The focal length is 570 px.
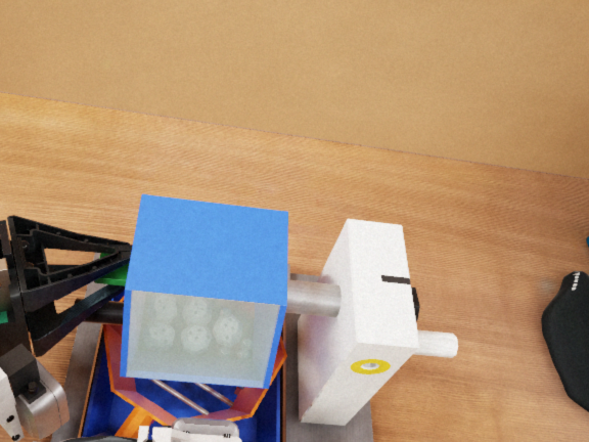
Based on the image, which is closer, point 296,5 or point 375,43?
point 296,5

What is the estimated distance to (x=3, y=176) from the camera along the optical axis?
1.857ft

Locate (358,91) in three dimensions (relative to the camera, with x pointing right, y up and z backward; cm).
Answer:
(7.0, 14.2, -63.1)

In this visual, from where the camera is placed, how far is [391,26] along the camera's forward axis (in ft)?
1.854

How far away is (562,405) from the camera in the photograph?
55.0 centimetres

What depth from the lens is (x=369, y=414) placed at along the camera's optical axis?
19.23 inches

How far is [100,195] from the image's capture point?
0.577 metres

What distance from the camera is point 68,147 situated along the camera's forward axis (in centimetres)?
60.4

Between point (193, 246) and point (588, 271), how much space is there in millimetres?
504

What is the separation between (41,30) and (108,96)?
10.0cm

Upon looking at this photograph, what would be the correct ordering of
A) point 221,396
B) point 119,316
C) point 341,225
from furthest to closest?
point 341,225
point 221,396
point 119,316

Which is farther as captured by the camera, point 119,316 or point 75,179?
point 75,179

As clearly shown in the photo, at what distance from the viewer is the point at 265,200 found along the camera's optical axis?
0.619 meters

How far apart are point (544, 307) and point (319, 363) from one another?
12.07 inches

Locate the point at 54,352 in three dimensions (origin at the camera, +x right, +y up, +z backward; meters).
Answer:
(-0.204, -0.112, -0.475)

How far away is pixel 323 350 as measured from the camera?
41.9 centimetres

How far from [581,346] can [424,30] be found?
34.6 centimetres

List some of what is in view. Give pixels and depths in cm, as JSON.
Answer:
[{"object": "machine", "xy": [344, 345], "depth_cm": 36.9}]
